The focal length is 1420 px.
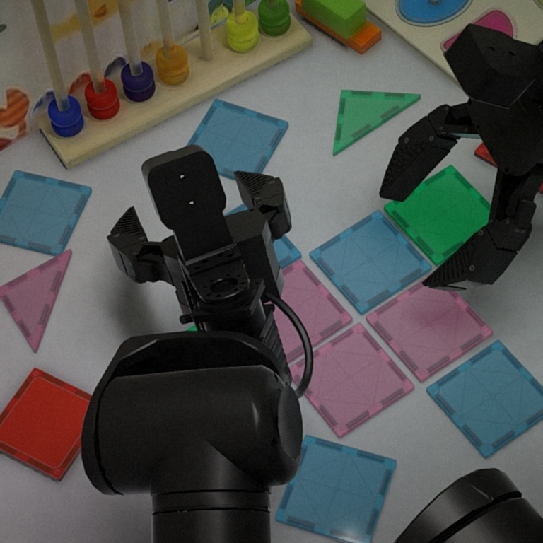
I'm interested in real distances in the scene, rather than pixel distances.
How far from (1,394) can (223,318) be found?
0.30 m

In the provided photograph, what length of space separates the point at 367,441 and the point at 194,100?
378 millimetres

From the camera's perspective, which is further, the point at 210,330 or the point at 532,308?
the point at 532,308

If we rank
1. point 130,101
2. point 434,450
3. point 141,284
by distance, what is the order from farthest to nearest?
point 130,101 > point 141,284 > point 434,450

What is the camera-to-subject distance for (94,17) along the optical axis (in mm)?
1256

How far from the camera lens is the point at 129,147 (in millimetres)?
1291

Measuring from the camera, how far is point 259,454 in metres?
0.85

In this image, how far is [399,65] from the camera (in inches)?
52.02

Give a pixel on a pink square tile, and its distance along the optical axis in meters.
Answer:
(372, 375), 1.140 meters

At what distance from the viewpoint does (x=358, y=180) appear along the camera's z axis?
125.3 cm

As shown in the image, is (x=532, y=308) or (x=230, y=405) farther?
(x=532, y=308)

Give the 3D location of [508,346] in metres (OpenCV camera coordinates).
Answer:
(0.192, 0.061, 1.152)

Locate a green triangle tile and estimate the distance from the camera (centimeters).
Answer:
(371,113), 128.6 centimeters

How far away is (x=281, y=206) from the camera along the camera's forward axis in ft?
3.62

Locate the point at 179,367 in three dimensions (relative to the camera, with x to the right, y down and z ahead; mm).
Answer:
(-62, 64, 948)

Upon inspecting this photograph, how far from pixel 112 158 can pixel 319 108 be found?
195 millimetres

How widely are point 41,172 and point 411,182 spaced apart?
345mm

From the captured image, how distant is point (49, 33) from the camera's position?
118.8cm

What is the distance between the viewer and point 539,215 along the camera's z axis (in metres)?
1.22

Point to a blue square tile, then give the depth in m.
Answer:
(334,471), 1.096 m
